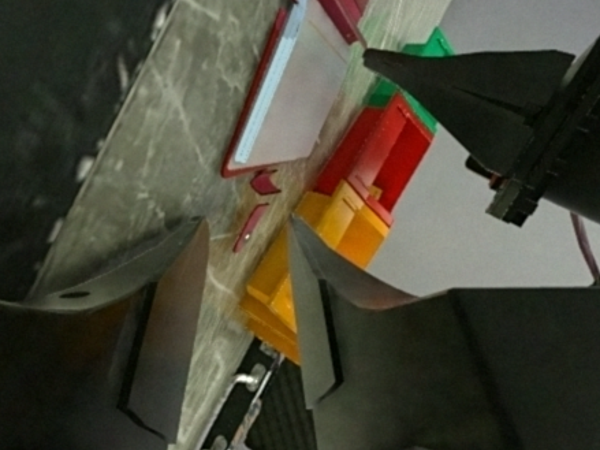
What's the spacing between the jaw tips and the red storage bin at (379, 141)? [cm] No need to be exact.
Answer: Looks like 23 centimetres.
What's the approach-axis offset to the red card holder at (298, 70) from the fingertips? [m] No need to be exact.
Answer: 0.05 metres more.
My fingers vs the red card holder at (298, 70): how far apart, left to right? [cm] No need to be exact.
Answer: From here, 2 centimetres to the right.
